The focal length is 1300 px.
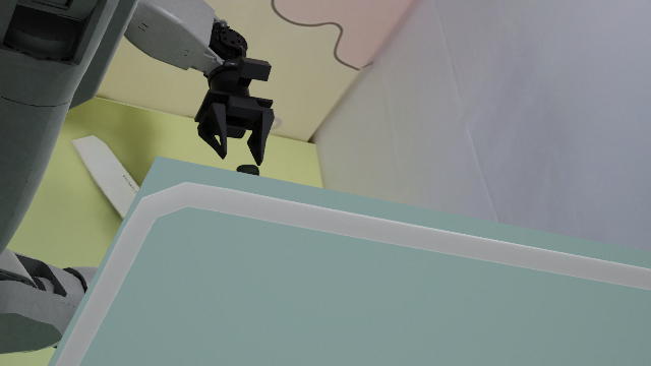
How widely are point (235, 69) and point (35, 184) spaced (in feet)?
2.29

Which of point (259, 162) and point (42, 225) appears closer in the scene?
point (259, 162)

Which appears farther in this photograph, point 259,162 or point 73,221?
point 73,221

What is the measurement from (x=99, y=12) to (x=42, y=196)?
3.067 ft

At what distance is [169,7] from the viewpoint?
192.9 centimetres

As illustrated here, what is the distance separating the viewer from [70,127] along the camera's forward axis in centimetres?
222.4

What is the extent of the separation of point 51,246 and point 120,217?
0.15m

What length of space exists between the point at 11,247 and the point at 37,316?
0.61m

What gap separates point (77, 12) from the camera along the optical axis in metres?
1.21

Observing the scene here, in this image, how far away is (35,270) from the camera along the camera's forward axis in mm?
1494

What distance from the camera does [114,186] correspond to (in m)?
2.17

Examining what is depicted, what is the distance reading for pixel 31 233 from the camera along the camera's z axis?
6.671ft

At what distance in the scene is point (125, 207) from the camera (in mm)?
2146

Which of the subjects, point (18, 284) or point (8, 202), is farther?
point (18, 284)

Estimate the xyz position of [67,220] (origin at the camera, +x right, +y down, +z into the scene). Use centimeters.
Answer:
(-41.3, 5.9, 208.4)

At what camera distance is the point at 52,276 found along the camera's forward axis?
1482 mm

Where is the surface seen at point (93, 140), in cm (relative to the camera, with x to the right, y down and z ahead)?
(-39.7, -7.2, 222.0)
